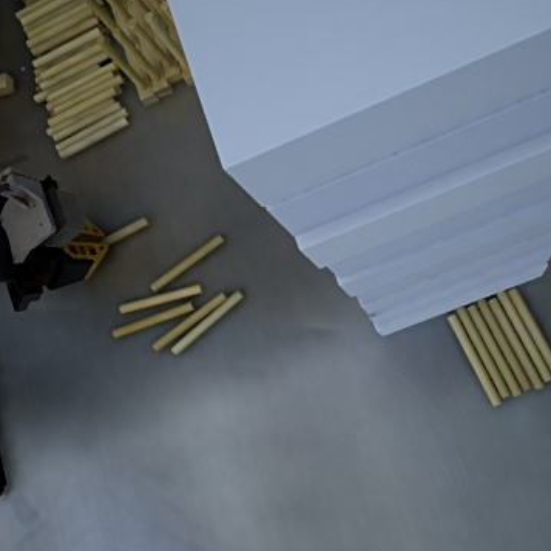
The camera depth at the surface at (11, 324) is 702 millimetres.
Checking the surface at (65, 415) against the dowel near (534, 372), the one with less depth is the dowel near (534, 372).
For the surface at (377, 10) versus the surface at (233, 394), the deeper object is the surface at (233, 394).
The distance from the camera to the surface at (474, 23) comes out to 186 millimetres.
